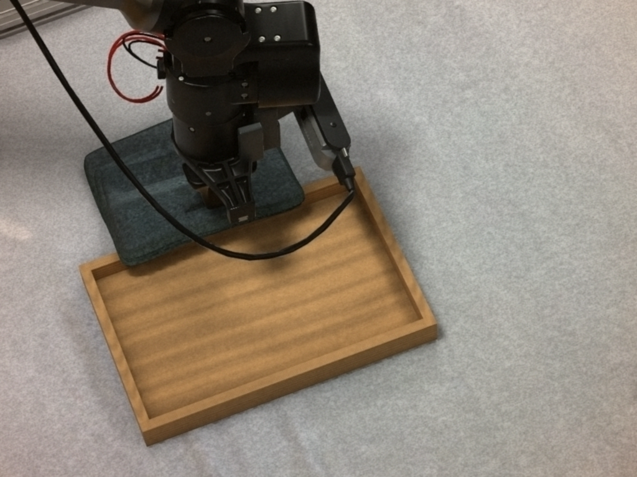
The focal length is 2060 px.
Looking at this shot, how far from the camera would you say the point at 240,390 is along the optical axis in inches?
61.39

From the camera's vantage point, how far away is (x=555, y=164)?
1686 mm

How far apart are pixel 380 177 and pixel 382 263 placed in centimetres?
9.0

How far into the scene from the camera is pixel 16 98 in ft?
5.753

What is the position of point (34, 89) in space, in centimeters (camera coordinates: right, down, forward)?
(-24.3, -12.8, 175.8)

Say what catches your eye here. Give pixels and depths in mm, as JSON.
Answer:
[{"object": "wooden tray wall", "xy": [329, 364], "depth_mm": 1570}]

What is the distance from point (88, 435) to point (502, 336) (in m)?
0.330

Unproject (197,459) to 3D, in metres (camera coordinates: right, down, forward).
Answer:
(-0.092, 0.168, 1.559)

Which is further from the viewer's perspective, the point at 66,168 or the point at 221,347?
the point at 66,168

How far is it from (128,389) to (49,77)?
1.089 feet

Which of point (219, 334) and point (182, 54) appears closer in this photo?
point (182, 54)

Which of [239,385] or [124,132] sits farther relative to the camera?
[124,132]

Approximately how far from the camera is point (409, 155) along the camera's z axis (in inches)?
66.89

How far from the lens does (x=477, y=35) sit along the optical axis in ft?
5.780

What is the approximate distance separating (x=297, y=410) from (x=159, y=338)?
4.91 inches

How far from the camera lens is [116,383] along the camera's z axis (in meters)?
1.599

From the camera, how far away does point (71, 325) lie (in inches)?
64.18

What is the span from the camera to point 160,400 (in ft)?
5.177
